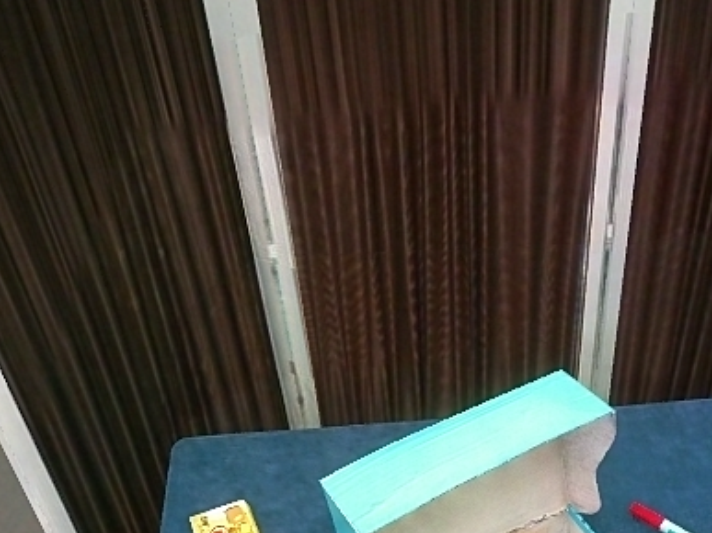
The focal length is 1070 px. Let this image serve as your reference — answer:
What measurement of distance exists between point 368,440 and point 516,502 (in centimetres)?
30.5

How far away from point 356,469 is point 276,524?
1.173 feet

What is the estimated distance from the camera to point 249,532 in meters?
1.347

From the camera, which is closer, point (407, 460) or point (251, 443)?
point (407, 460)

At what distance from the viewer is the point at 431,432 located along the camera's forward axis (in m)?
1.084

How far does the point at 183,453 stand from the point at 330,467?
21.0 cm

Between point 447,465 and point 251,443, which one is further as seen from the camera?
point 251,443

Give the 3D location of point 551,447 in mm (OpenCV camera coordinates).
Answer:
(214, 200, 1195)

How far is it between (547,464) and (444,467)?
21.3 cm

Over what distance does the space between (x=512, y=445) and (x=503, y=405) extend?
0.066 meters

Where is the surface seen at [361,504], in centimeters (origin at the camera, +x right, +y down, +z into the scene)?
(0.5, 22.7, 101.8)

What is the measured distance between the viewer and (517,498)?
3.957 ft

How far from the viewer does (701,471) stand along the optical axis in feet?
4.535

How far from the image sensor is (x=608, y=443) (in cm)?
113.3

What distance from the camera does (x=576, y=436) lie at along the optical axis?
3.845 ft

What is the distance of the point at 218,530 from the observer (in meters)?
1.352

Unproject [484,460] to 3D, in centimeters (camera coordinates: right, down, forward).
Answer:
(12.3, 18.6, 103.4)

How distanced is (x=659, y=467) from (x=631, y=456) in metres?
0.036

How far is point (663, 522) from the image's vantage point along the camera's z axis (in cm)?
131.3

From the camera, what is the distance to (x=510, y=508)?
47.53 inches
